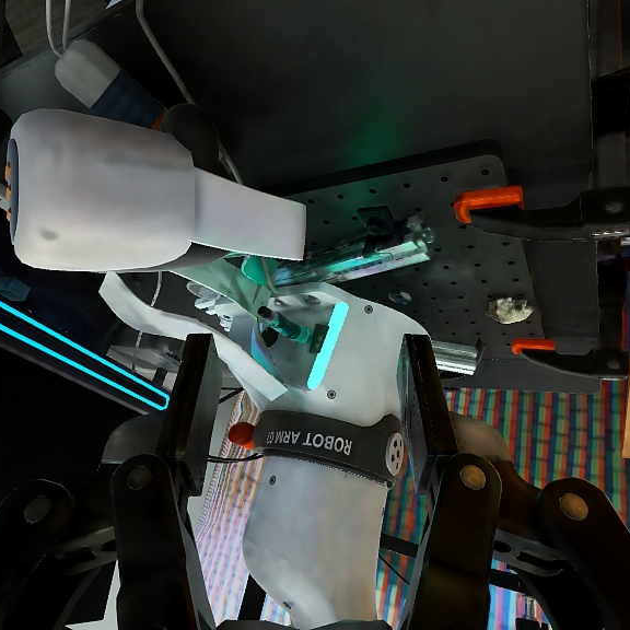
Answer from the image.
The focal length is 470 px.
Query: Report the distance the hand controller located at (107, 82) lies ahead of the fingertips along the gripper's heading.
Result: Approximately 20.8 centimeters.
Query: Say whether the arm needs to shift left or right to align with the hand controller located at (107, 82).
Result: Left.
Query: Is the separation between pixel (403, 83) and the tool tip below 10 centimeters? Yes or no?
Result: No.
Query: Where does the white headset located at (70, 189) sit laterally compared with the fingertips?
Result: Left by 11.5 centimeters.
Query: how far away is pixel (348, 41) from the camera in this shot
Result: Approximately 25.2 centimeters.
Query: How far must the jaws travel forward to reach the level of the white headset located at (70, 189)?
Result: Approximately 11.0 centimeters.
Query: In the left-right direction, how far is pixel (348, 41) from the fingers?
Result: Right by 1.9 centimeters.
